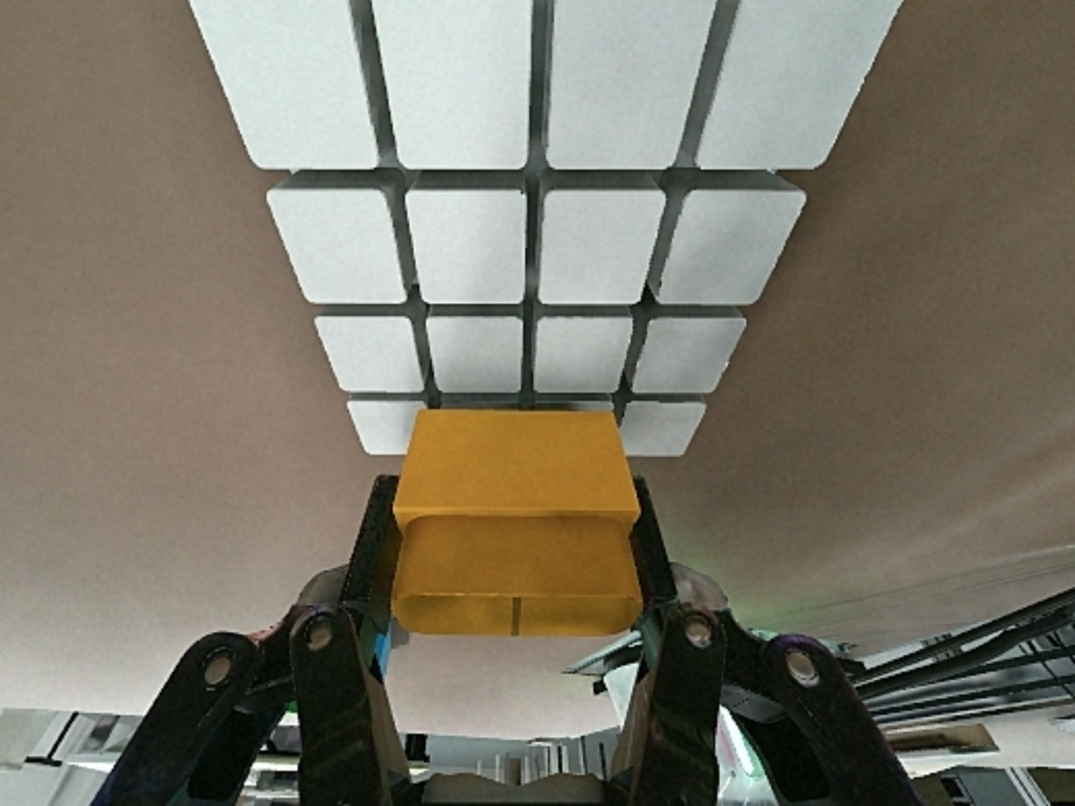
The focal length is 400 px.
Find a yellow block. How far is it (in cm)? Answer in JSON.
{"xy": [495, 521], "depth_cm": 9.9}
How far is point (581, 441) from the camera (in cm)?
11.5
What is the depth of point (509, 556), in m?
0.092
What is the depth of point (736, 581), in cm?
29.4
